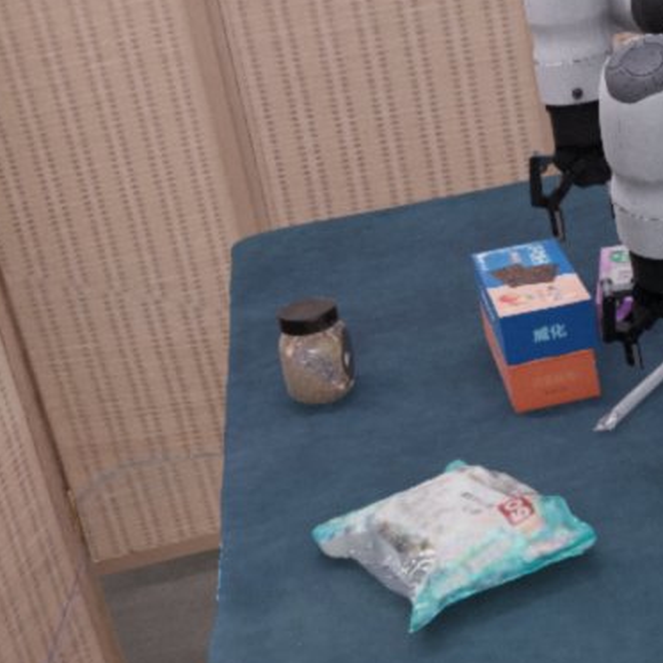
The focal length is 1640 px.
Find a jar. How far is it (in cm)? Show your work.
Pixel: (324, 375)
Edge pixels: (311, 334), (328, 401)
Apparent size = √((328 - 311)² + (401 - 334)²) = 69 px
True size ≈ 7.6 cm
Distance from the camera = focal length · true size / apparent size = 1640 · 7.6 / 69 = 180.6 cm
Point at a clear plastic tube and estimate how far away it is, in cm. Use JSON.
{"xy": [656, 374], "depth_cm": 168.4}
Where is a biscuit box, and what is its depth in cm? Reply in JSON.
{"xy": [580, 377], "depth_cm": 167.7}
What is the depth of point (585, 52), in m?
1.756
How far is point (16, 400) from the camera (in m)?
2.280
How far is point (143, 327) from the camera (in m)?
2.881
